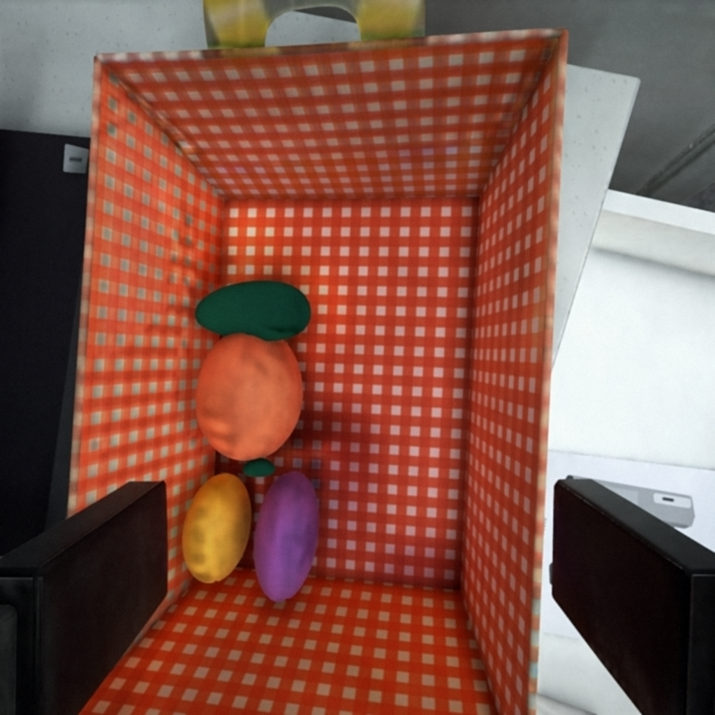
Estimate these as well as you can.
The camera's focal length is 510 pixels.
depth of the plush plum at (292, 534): 0.236 m
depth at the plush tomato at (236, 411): 0.237 m
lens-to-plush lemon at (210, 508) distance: 0.247 m
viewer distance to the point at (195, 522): 0.244 m
